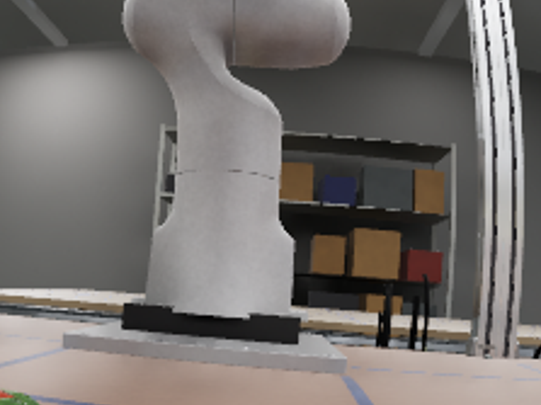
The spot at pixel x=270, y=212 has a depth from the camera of 55.5 centimetres.
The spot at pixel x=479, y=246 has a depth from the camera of 72.7 centimetres.
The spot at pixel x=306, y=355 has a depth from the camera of 44.5 centimetres.
